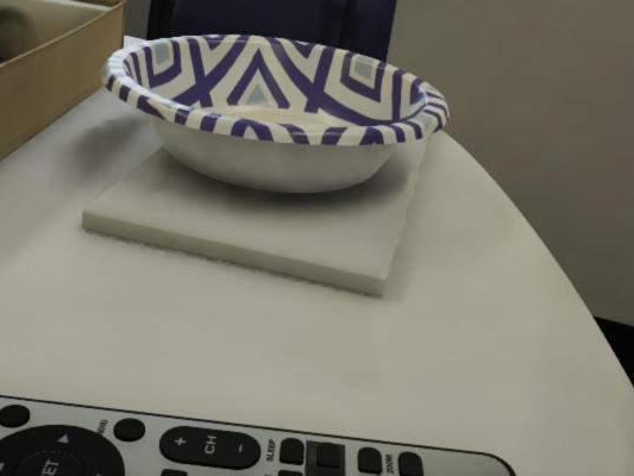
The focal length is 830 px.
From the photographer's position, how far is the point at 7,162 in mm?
356

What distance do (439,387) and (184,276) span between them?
0.097 meters

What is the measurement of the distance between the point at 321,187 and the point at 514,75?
1485 millimetres

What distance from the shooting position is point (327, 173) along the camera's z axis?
33.1 centimetres

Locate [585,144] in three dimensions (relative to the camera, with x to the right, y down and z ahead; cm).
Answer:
(56.4, -19.6, 174.6)

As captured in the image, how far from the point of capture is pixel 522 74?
1725 mm

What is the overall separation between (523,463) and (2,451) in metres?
0.133

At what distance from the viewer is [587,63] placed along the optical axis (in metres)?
1.683

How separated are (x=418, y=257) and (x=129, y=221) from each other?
0.112 meters

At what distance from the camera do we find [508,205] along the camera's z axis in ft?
1.286

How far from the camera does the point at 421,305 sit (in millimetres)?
295

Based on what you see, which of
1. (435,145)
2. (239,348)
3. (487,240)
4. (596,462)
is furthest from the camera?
(435,145)

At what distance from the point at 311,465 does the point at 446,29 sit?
5.405ft

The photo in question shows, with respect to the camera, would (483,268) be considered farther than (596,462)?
Yes

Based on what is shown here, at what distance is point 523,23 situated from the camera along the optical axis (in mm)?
1685

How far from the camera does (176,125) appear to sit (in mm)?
326

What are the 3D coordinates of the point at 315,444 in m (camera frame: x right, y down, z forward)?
(0.000, 0.046, 0.186)

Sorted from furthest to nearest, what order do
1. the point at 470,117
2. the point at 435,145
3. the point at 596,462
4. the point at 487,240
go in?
the point at 470,117
the point at 435,145
the point at 487,240
the point at 596,462

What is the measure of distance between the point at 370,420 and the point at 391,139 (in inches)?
4.84

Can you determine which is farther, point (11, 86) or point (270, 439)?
point (11, 86)

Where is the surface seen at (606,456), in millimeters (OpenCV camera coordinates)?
(81, 61, 232)

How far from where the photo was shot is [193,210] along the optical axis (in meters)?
0.318

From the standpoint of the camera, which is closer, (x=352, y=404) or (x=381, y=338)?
(x=352, y=404)
